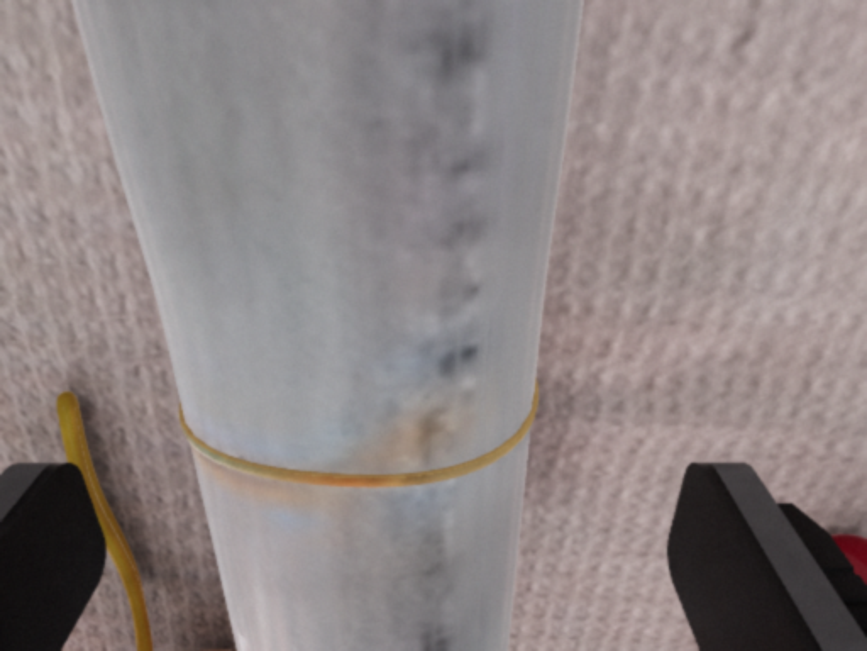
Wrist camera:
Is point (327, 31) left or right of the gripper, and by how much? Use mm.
left: 5 mm
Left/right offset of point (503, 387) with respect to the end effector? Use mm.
right: 19 mm
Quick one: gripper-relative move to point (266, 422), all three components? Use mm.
left: 21 mm; up: 3 mm; forward: 10 mm
